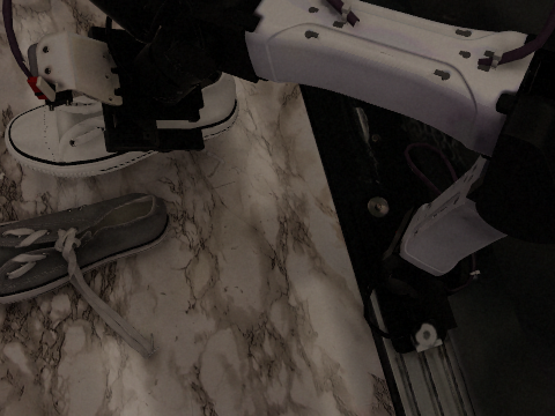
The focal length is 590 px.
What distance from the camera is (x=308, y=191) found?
30.62 inches

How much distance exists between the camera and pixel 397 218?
779 millimetres

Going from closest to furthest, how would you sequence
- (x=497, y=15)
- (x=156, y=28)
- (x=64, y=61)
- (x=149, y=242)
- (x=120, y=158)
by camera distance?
1. (x=156, y=28)
2. (x=64, y=61)
3. (x=120, y=158)
4. (x=149, y=242)
5. (x=497, y=15)

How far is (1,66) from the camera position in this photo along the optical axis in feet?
2.445

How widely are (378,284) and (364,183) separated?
140 millimetres

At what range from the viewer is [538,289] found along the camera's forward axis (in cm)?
79.9

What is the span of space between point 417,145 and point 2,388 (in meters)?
0.583

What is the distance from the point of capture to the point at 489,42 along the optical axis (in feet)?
1.166

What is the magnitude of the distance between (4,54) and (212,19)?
469mm

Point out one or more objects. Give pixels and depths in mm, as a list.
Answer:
- grey shoe (115, 223): 702 mm

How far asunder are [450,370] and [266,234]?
11.71 inches

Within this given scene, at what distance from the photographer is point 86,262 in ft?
2.191

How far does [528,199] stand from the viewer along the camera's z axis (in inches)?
14.58

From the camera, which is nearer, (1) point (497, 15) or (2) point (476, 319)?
(2) point (476, 319)

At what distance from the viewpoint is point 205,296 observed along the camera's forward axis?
0.719 m

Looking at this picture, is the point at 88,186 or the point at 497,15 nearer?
the point at 88,186

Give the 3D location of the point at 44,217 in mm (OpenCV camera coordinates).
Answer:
(-264, 11, 664)

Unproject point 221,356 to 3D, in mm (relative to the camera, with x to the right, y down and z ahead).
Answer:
(-67, 179, 704)
